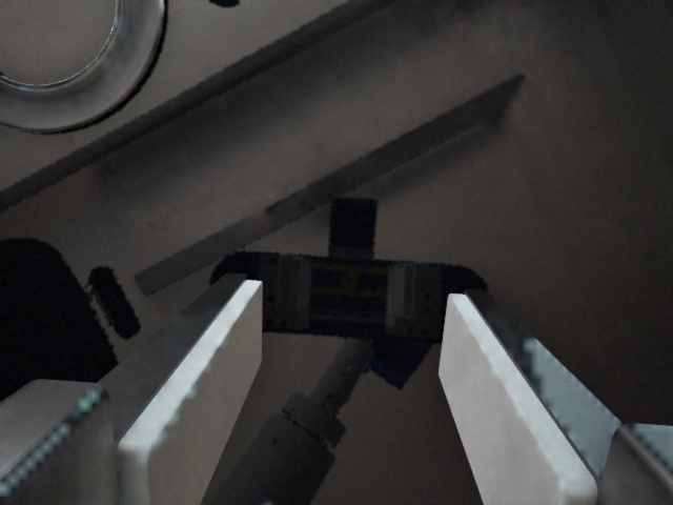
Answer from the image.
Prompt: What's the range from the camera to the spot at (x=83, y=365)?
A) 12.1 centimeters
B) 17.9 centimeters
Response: A

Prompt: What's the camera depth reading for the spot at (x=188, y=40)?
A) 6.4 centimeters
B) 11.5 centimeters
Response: B

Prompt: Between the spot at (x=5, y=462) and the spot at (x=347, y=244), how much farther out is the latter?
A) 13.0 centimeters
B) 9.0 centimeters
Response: B

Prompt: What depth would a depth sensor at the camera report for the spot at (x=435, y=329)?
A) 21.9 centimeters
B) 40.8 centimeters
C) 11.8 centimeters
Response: C

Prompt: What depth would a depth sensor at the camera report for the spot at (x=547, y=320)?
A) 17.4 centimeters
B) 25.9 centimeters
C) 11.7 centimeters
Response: C

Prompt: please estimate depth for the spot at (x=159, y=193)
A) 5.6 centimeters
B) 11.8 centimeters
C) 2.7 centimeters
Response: B

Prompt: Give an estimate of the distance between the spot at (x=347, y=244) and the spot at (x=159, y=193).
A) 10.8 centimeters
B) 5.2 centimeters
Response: B

